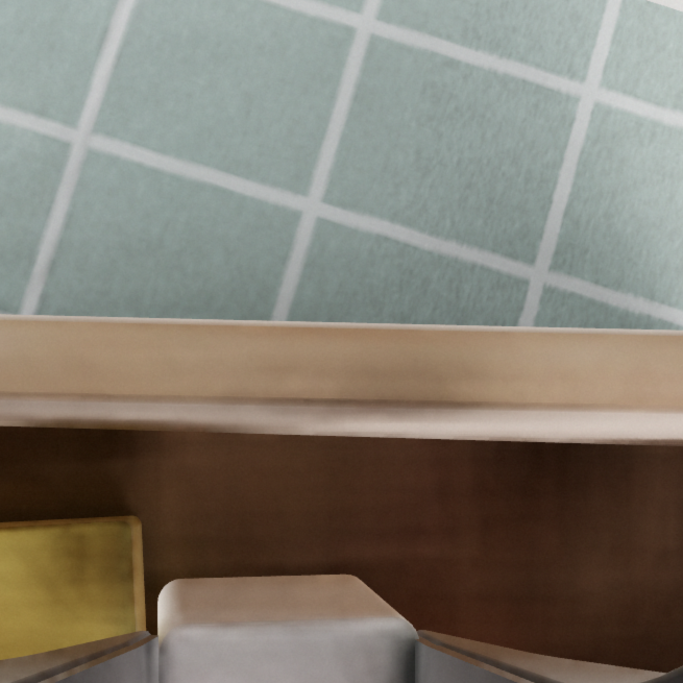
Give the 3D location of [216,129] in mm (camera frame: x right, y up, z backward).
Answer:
(-25, 41, -230)

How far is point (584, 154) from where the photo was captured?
0.236 m

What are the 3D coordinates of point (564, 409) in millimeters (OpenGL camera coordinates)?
(18, -6, -96)

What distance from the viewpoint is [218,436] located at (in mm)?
215

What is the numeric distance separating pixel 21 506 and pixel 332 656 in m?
0.113

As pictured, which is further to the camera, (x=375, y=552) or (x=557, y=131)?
(x=557, y=131)

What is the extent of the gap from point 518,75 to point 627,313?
0.052m

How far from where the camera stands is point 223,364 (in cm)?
9.1

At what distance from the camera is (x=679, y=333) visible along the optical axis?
97mm

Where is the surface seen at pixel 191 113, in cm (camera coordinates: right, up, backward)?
(-3.0, 4.5, -23.0)

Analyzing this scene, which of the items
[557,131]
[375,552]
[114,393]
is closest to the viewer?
[114,393]

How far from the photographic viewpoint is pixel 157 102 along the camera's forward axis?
229 millimetres

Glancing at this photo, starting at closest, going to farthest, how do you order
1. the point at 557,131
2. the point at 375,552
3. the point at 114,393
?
the point at 114,393, the point at 375,552, the point at 557,131

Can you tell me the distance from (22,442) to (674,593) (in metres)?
0.125

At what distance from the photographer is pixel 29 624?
0.584ft

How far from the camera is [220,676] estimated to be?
11.1cm

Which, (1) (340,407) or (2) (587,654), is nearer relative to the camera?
(1) (340,407)

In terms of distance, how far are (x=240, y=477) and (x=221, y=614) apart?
0.324 feet

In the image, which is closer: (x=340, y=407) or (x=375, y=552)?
(x=340, y=407)

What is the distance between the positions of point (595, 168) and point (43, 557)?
132mm

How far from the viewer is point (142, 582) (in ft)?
0.672

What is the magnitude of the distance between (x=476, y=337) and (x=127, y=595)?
105 millimetres

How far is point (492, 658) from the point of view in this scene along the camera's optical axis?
0.085 meters
